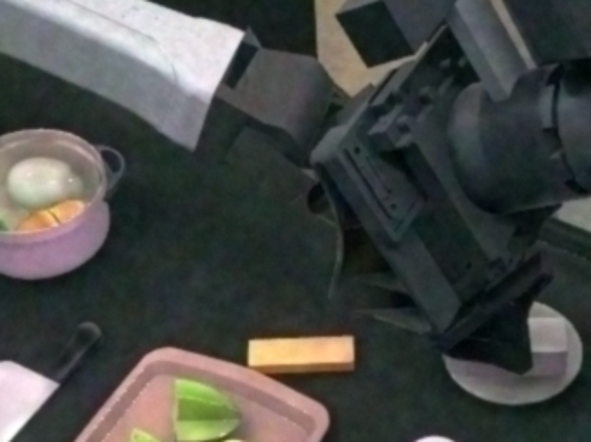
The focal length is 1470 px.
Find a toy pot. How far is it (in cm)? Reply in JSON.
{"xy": [54, 244], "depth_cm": 108.7}
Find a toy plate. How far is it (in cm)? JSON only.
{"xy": [536, 385], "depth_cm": 102.8}
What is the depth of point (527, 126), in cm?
58.6
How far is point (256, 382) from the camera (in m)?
1.030
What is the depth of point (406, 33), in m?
0.553
